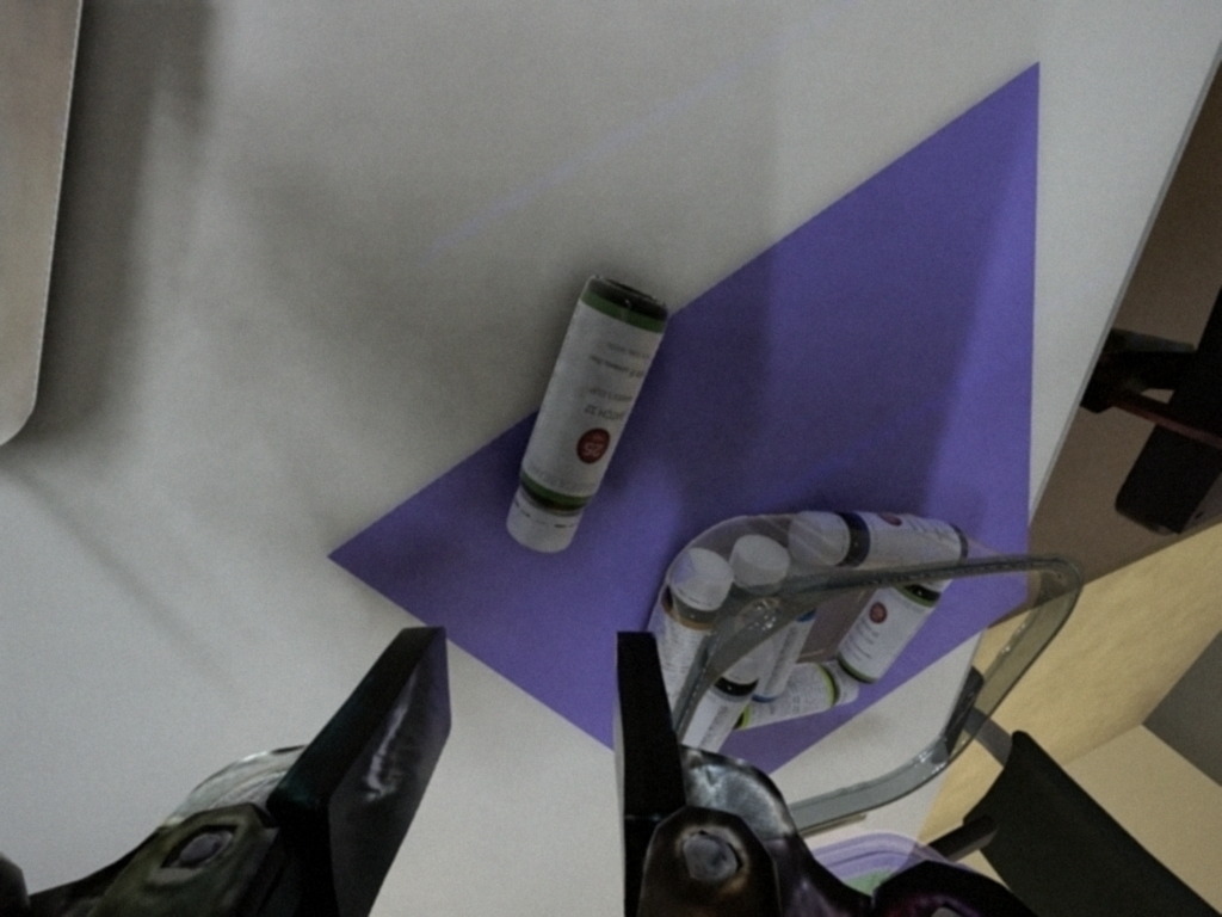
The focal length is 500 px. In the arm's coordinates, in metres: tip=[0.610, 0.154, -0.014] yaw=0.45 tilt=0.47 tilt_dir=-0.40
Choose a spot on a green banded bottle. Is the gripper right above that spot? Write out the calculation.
Green banded bottle: pixel (585, 402)
Spot straight below the gripper: (485, 460)
Error right in the picture ≈ 0.026 m
Error up in the picture ≈ 0.025 m
Picture right, in the arm's axes = (cos(yaw), sin(yaw)) = (cos(0.45), sin(0.45)) = (0.900, 0.435)
Picture up, in the arm's axes = (-sin(yaw), cos(yaw)) = (-0.435, 0.900)
Move = error right · picture right + error up · picture up = 0.026 · (0.900, 0.435) + 0.025 · (-0.435, 0.900) = (0.013, 0.034) m
Target = tip + move = (0.610, 0.154) + (0.013, 0.034) = (0.623, 0.188) m
Length of the move = √(0.013² + 0.034²) = 0.036 m
Lined up (within 0.02 m)? 0.036 ≥ 0.02, so no
